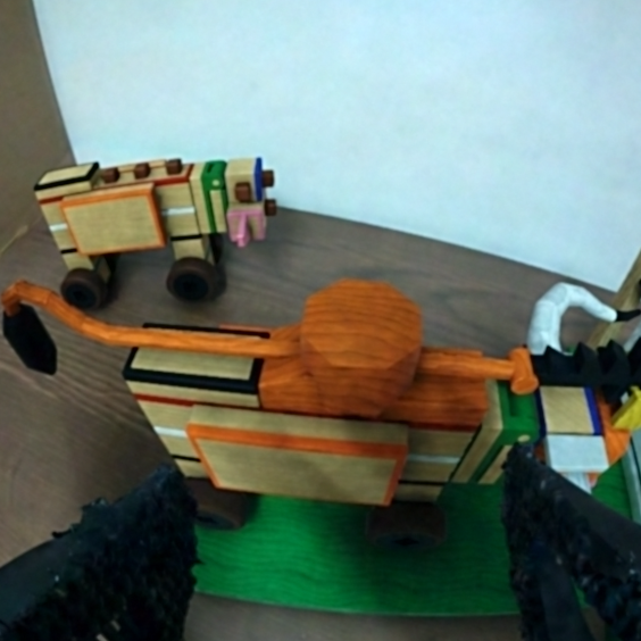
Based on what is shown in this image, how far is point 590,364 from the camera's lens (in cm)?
15.9

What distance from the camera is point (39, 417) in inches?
14.43

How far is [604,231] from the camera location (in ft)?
1.423

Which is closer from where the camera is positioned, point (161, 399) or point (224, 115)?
point (161, 399)

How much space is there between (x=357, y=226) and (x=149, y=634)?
0.523 meters

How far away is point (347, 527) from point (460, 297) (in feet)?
0.925

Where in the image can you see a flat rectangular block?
[272,460]

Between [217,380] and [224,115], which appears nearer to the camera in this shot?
[217,380]

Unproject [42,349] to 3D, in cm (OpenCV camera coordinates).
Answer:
(-14.4, 1.2, 20.1)

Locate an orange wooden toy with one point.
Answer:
(331, 373)

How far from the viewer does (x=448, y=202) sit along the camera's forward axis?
1.620 feet

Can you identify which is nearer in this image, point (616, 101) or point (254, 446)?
point (254, 446)

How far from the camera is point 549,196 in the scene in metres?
0.436

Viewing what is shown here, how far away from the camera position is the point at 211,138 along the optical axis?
54.0 cm

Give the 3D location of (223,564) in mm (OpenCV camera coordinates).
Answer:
(-67, 162, 265)

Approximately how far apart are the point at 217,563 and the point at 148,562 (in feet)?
0.758

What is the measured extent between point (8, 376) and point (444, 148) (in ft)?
1.732

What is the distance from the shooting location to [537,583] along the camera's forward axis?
7.1 centimetres

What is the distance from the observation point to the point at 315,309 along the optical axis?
0.539 feet
